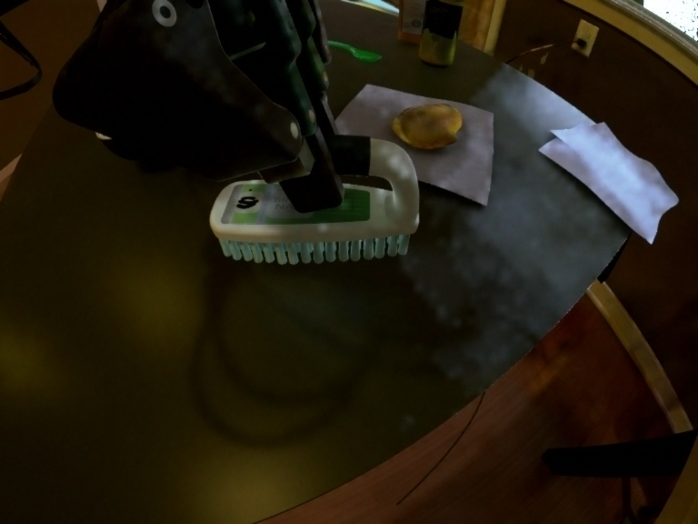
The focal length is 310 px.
[request] How far does the camera sit from the wall socket near <584, 28>?
[reply] 56.6 cm
[request] How far does the camera sit from the white scrub brush near <268, 210>?
[reply] 14.5 cm
[request] How far does the camera sit from the white paper sheet near <629, 186>?
[reply] 26.4 cm
[request] How far does the camera sit from the surface at <121, 336>?
[reply] 17.4 cm
[request] How far does the camera sit from the surface at <395, 131>?
[reply] 27.6 cm
[request] How far does the camera sit from the surface at <177, 353>?
[reply] 17.1 cm
[request] Is the surface at <520, 121> more in the foreground than the surface at <264, 156>?
[reply] nope
[request] The surface at <263, 305> and the surface at <607, 184>: which is further from the camera?
[reply] the surface at <607, 184>
